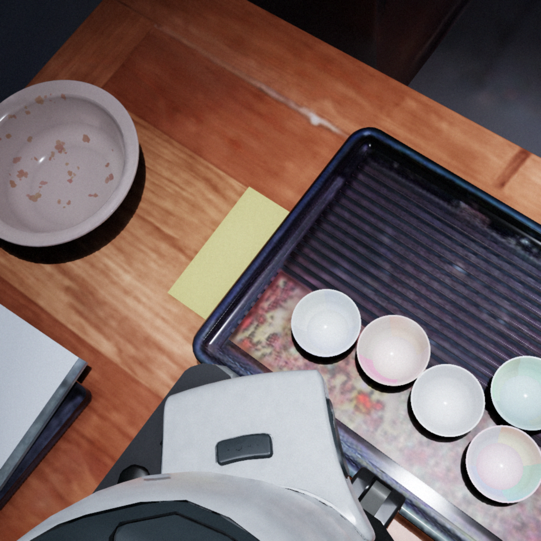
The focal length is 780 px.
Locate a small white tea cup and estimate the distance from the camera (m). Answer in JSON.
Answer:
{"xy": [447, 409], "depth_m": 0.621}

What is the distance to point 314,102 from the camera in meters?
0.783

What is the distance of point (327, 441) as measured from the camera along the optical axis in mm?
278

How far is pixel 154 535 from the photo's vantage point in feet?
0.460

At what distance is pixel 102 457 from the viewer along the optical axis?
27.46 inches

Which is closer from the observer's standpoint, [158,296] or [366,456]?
[366,456]

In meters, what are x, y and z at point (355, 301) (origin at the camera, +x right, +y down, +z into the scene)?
(0.073, 0.027, 0.668)

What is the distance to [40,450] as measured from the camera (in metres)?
0.688

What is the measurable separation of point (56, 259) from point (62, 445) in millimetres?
182

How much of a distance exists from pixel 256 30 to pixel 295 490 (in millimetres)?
643

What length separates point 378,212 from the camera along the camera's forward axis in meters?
0.687

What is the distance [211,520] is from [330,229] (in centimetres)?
55.2

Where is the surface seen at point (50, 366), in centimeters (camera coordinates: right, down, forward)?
(-19.8, 8.6, 69.7)

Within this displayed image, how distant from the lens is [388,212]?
690 mm

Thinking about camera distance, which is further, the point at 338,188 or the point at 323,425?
the point at 338,188

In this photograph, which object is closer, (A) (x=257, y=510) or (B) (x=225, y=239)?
(A) (x=257, y=510)

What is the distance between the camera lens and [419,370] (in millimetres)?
610
